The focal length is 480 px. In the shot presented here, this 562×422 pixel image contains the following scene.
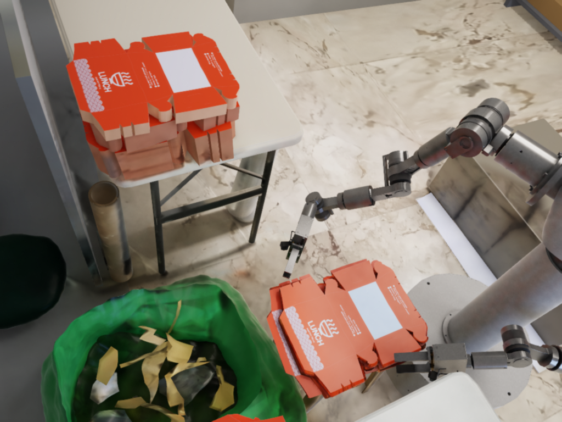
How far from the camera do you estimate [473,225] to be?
7.607 feet

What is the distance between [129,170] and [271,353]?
757mm

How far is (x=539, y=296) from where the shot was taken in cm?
133.9

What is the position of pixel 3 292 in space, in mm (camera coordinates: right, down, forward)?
(-983, 288, 1699)

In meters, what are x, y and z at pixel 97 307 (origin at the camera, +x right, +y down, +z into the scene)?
(-0.573, 0.300, 1.499)

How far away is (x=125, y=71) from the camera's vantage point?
1.307 m

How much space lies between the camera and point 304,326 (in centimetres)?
143.9

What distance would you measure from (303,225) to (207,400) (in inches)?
24.84

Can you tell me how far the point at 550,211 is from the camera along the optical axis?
117.7cm

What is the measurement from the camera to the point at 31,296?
67.49 inches

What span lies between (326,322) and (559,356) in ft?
2.095

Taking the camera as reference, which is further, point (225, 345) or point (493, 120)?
point (225, 345)

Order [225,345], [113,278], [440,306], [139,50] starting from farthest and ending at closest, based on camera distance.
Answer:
[113,278]
[440,306]
[225,345]
[139,50]

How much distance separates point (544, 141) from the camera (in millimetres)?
2361

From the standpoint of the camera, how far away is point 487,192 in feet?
7.169

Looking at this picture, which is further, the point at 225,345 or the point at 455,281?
the point at 455,281

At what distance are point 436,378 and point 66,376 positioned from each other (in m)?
1.050
